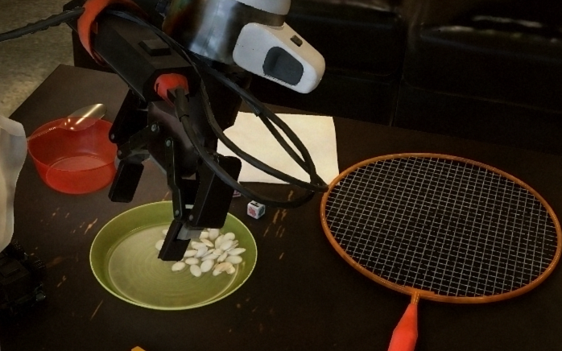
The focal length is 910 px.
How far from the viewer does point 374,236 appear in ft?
3.532

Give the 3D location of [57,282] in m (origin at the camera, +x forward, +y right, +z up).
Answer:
(0.996, -0.244, -0.117)

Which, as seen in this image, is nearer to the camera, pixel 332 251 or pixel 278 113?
pixel 332 251

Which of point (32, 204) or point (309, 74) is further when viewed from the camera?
point (32, 204)

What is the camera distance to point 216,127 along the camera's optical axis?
597 millimetres

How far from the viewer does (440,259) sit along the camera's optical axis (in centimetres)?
106.2

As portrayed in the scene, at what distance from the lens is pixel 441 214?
1122 millimetres

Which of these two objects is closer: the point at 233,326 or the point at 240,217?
the point at 233,326

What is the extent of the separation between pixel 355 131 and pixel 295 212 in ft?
0.693

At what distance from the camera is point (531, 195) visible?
46.06 inches

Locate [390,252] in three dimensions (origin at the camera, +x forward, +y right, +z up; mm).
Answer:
(1068, 129, -91)

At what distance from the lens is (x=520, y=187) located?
1.184 meters

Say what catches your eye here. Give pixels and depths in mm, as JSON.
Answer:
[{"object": "green plate", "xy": [121, 244], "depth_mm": 1051}]

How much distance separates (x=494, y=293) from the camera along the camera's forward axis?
40.09 inches

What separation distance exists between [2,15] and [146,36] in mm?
1890

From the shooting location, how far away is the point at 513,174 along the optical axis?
1215 millimetres

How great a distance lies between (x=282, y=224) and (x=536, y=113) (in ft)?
2.389

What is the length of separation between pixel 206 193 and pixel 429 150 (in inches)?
24.48
